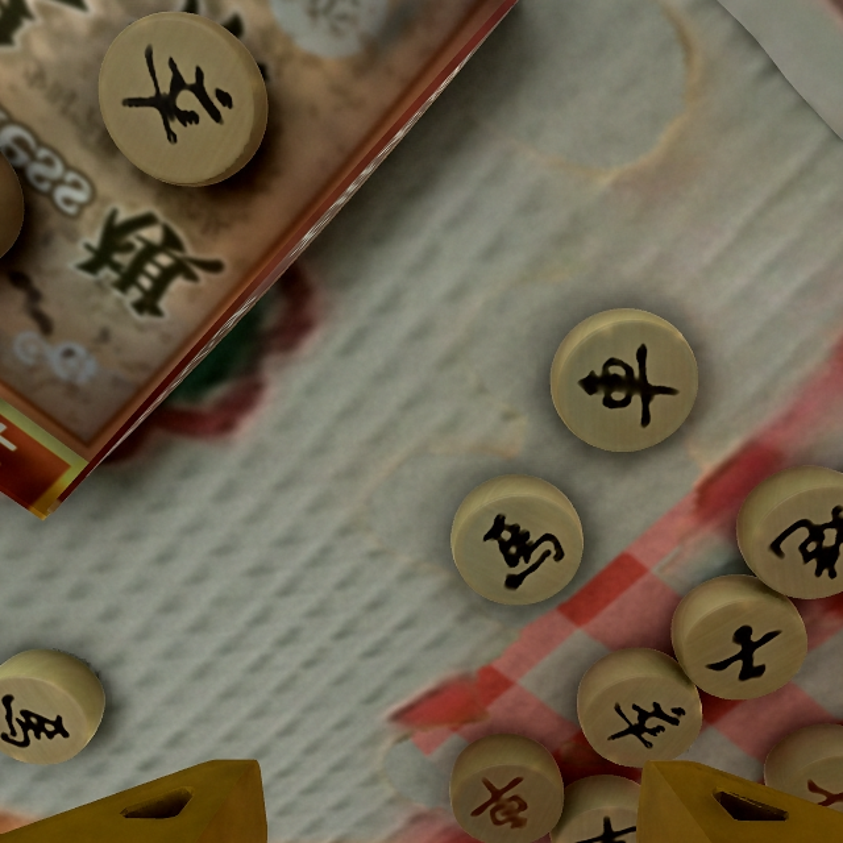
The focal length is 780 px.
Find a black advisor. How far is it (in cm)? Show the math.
Location: (748, 618)
Edge pixels: (710, 579), (767, 694)
Size in pixels = √((767 − 710)² + (694 − 579)²) = 128 px
Actual size ≈ 2.7 cm
Distance = focal length × actual size / size in pixels = 780 × 2.7 / 128 = 16.5 cm
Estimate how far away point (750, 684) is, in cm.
16.3
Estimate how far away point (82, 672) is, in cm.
17.6
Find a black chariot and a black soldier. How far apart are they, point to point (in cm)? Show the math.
Black chariot: at (613, 353), depth ≈ 13.8 cm
Black soldier: at (618, 715), depth ≈ 16.7 cm
Gap in the image plane ≈ 7.6 cm
Depth gap = 16.7 − 13.8 = 2.9 cm
Distance = √(gap in the image plane² + depth gap²) = √(7.6² + 2.9²) = 8.1 cm
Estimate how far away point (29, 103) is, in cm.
13.6
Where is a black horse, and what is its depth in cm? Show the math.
Location: (497, 526)
Edge pixels: (450, 539), (583, 539)
Size in pixels = 583 − 450 = 133 px
Actual size ≈ 2.6 cm
Distance = focal length × actual size / size in pixels = 780 × 2.6 / 133 = 15.2 cm
